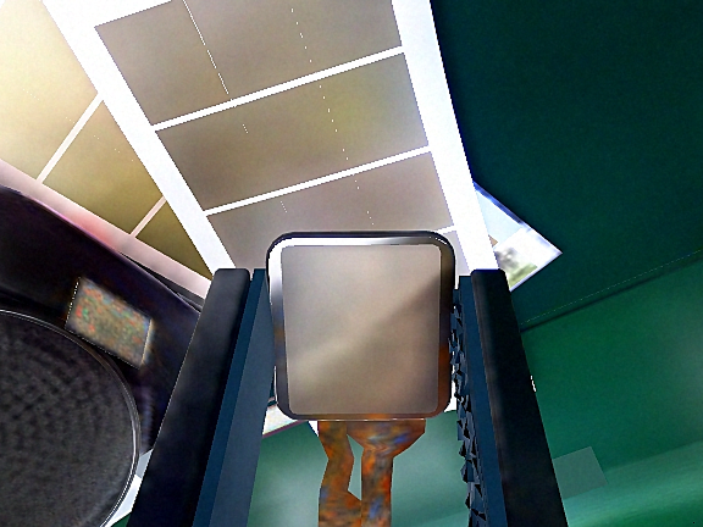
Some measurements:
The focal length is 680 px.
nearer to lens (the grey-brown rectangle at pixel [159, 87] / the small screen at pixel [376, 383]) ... the small screen
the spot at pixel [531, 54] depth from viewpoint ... 0.212 m
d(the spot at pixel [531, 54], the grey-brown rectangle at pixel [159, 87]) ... 0.116 m
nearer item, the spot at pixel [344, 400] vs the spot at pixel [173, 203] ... the spot at pixel [344, 400]
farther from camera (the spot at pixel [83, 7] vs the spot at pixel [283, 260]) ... the spot at pixel [83, 7]
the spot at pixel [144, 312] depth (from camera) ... 0.251 m
